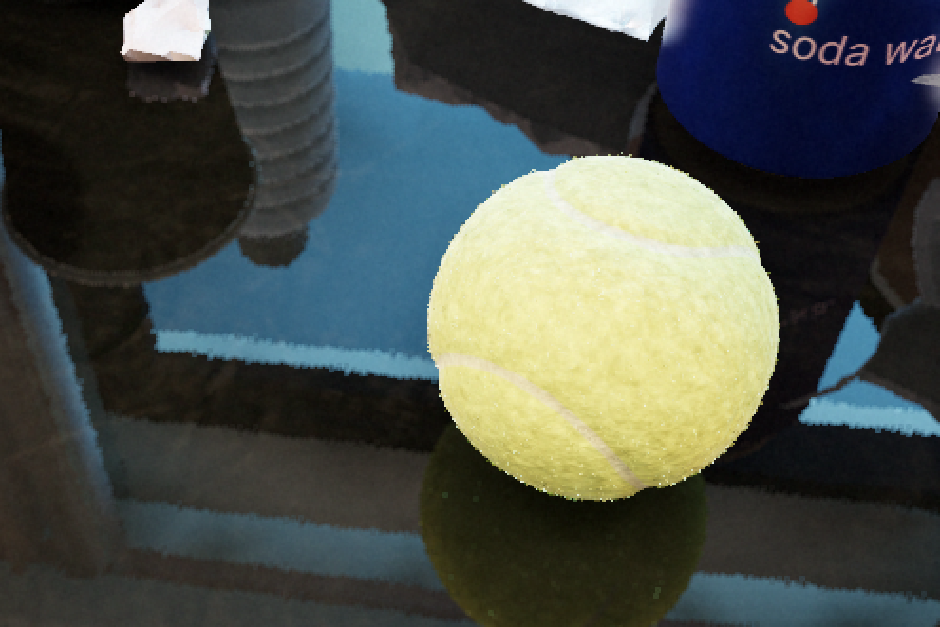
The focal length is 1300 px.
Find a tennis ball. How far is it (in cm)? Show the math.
Position in the image: (582, 380)
Opposite edges: (438, 370), (770, 282)
Size in pixels = sqrt((770 - 438)**2 + (370 - 282)**2) = 343 px
Physical size ~ 5.8 cm
Distance = focal length * physical size / size in pixels = 1300 * 5.8 / 343 = 22.0 cm
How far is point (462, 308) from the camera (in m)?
0.221
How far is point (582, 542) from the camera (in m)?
0.247
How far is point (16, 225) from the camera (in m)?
0.303
